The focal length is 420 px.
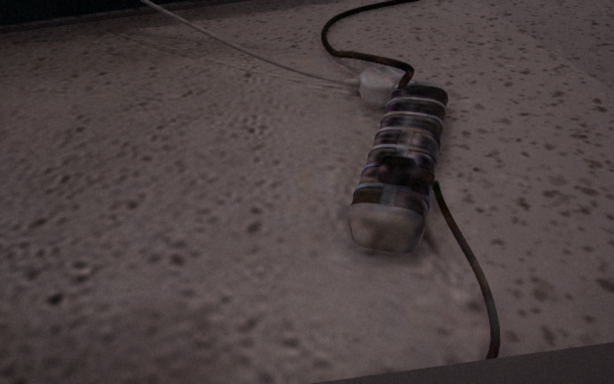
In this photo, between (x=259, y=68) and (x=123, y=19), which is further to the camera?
(x=123, y=19)

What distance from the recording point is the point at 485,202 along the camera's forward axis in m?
0.408

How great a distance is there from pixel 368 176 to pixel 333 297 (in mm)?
121

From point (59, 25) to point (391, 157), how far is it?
37.44 inches

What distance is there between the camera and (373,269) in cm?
35.9

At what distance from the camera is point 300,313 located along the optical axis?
333mm

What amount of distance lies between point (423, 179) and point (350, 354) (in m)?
0.158

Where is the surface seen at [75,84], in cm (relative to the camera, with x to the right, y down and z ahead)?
(-39.1, -18.0, 71.4)

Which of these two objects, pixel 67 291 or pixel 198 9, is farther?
pixel 198 9

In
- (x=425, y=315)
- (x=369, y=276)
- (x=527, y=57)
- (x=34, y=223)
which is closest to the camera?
(x=425, y=315)

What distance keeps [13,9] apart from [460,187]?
1.069 meters

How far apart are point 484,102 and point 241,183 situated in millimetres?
330

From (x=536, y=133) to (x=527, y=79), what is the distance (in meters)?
0.138

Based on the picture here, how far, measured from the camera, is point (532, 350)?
29.2 cm

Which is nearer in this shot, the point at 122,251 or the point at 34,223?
the point at 122,251

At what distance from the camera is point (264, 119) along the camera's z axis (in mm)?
567

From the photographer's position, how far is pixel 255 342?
0.318 metres

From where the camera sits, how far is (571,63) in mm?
603

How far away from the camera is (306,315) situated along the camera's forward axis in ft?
1.086

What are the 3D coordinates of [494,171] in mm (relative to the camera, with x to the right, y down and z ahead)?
(195, -21, 441)

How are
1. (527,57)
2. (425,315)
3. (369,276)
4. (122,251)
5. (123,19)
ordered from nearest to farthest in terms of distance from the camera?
(425,315) < (369,276) < (122,251) < (527,57) < (123,19)

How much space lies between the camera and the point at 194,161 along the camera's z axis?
507 millimetres

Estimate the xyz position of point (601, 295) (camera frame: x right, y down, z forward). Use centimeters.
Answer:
(22.2, 7.8, 32.0)
